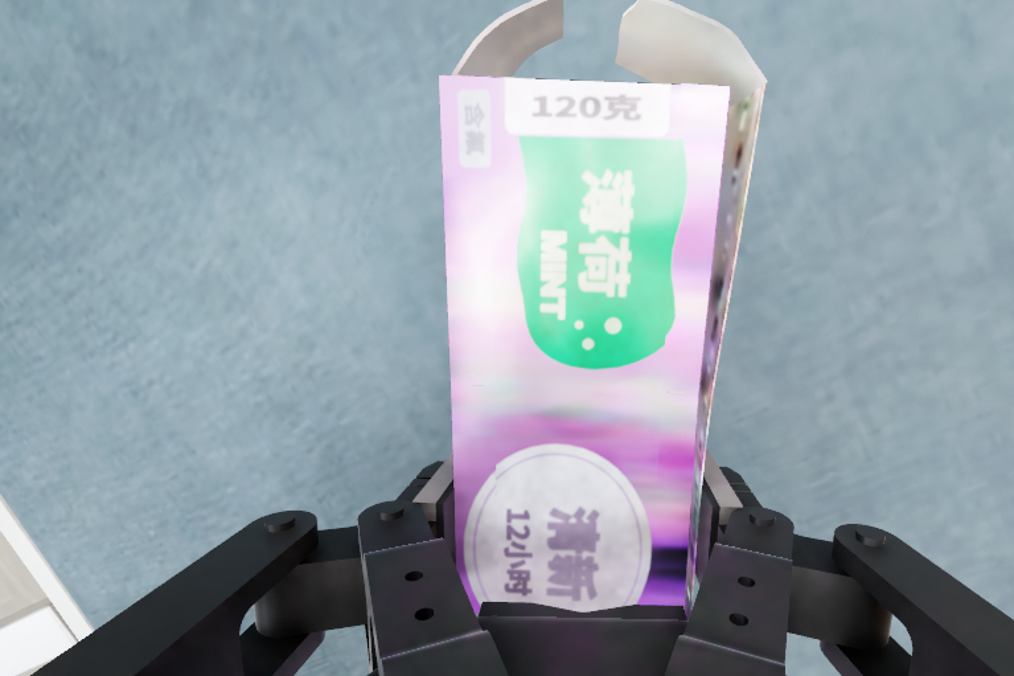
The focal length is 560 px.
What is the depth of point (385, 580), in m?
0.079
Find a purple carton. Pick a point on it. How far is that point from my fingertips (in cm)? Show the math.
Where the fingertips would meet: at (581, 484), depth ≈ 15.2 cm
Purple carton: at (571, 422), depth ≈ 12.0 cm
Ahead = object depth − fingertip depth = 12.0 − 15.2 = -3.2 cm
Right of the fingertips ≈ -0.2 cm
Down from the fingertips ≈ -2.0 cm
Total distance = √(ahead² + right² + down²) = √((-3.2)² + (-0.2)² + (-2.0)²) = 3.8 cm
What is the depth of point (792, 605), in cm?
10.5
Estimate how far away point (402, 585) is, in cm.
7.8
